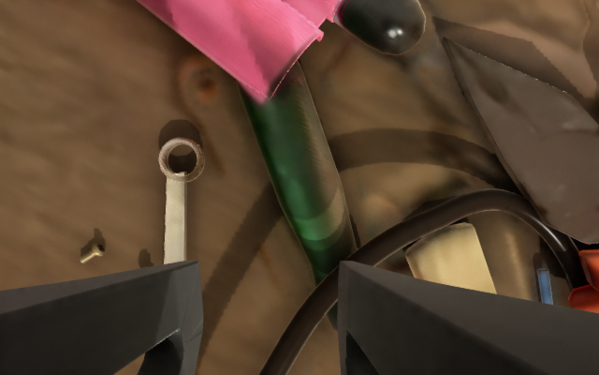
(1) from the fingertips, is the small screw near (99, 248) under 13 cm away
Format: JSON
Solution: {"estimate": true}
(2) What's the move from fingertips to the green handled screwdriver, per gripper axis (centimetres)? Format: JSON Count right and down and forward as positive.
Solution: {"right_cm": 0.3, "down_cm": -2.2, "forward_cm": 4.4}
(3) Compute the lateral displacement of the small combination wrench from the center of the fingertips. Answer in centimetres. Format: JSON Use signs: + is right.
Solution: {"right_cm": -3.3}
